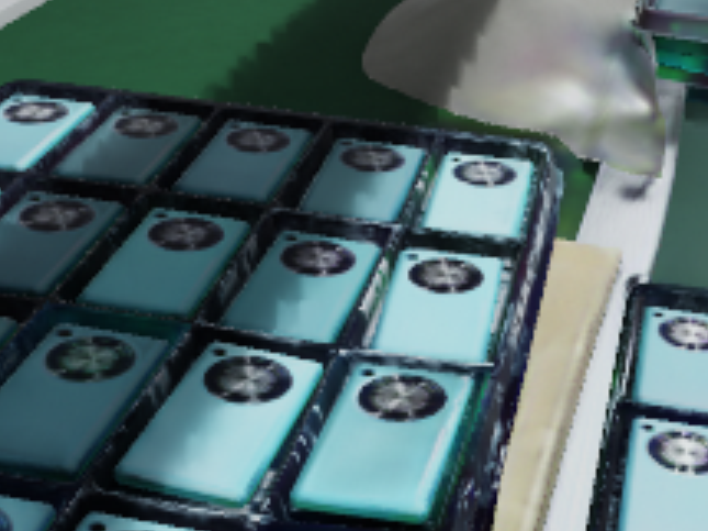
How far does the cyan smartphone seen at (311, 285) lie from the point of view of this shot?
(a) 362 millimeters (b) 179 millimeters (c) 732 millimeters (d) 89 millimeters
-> c
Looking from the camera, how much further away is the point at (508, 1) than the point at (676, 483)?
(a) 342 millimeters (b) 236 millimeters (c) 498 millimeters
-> c
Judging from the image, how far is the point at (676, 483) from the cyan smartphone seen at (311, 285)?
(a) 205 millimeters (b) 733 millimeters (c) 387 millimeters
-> a
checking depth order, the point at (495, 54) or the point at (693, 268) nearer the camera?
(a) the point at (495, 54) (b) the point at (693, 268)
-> b
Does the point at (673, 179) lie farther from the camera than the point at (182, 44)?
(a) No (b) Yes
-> a
